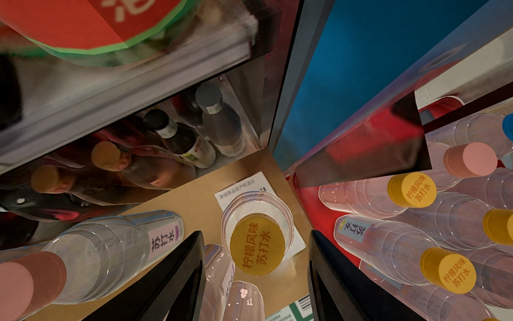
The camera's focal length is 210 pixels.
**Question:** How much up or down, in tool terms, separates the jaws' aim from the yellow cap bottle near <379, 247>? Use cm. Return JSON. Use signs: + is up.
**Answer:** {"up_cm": -10.3}

**Question:** Is the bottle near <179, 133> leftward or rightward of the gripper? Return JSON.
**Answer:** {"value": "left"}

**Question:** Lateral offset, tool tip to the spot at pixel <134, 125>? Use cm. Return JSON. Positive means left.
**Answer:** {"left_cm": 19.0}

**Question:** State the lateral offset of the yellow cap bottle near <379, 247> with respect to the gripper tips. Use cm. Return JSON. Use signs: + is left.
**Answer:** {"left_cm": -13.1}

**Question:** Is the spot at pixel <201, 202> rightward of where the gripper currently is? Return JSON.
**Answer:** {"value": false}

